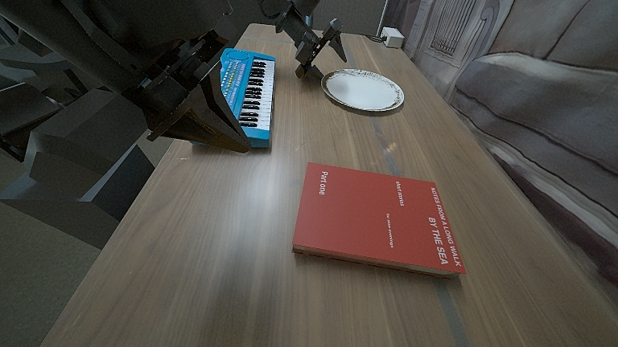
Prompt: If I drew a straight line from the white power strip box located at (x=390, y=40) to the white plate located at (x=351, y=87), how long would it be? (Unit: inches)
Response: 19.4

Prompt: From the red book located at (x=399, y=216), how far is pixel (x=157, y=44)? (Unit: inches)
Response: 13.2

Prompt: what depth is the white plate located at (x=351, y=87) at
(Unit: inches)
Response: 25.5

